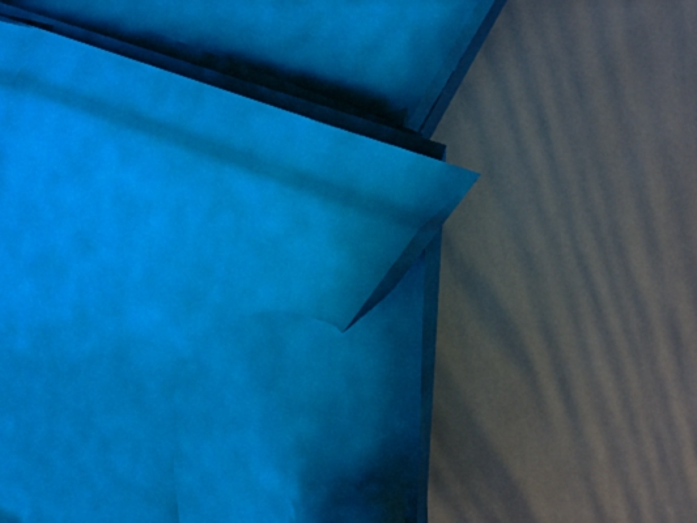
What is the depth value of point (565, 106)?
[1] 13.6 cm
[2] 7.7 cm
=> 1
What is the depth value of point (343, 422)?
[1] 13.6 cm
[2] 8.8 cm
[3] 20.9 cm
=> 2
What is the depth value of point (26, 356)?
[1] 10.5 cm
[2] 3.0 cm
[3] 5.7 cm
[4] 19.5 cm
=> 1
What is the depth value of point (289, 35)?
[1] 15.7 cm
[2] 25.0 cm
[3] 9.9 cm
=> 3
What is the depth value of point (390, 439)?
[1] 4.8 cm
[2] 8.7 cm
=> 2
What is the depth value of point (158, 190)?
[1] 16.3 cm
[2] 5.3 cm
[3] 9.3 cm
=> 3
